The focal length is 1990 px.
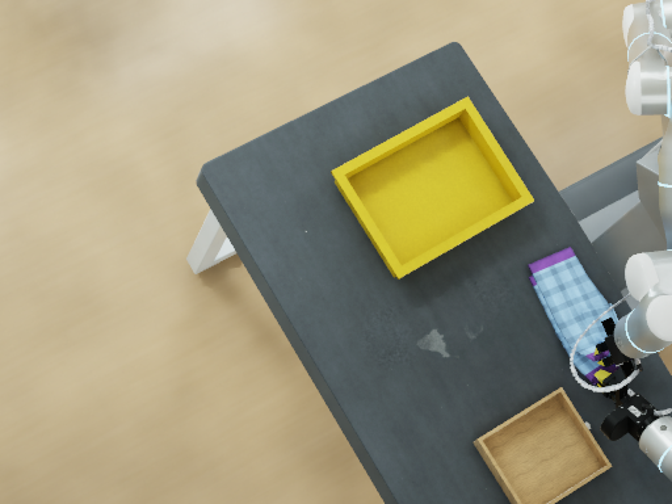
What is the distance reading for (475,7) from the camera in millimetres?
5583

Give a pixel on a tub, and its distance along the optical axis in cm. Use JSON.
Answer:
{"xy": [429, 190], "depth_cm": 457.1}

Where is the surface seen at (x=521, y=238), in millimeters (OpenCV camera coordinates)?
(428, -32, 4591)

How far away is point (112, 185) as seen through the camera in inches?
205.53

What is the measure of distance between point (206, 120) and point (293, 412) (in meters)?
0.823

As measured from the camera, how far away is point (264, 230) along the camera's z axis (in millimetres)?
4468

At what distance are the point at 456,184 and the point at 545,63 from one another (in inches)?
43.38

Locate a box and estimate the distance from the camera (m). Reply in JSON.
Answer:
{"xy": [557, 440], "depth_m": 4.468}

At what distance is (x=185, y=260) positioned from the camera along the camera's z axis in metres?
5.205

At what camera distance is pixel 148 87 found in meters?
5.317

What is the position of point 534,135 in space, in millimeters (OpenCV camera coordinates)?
(551, -322, 5511)

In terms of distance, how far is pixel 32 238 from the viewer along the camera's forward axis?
16.854ft

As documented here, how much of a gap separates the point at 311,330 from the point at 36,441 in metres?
0.950

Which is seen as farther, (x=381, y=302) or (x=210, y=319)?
(x=210, y=319)

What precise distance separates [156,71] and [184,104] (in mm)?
116

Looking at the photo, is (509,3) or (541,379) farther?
(509,3)

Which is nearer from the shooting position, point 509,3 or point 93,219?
point 93,219

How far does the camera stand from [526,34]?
5592mm

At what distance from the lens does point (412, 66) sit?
4.654m
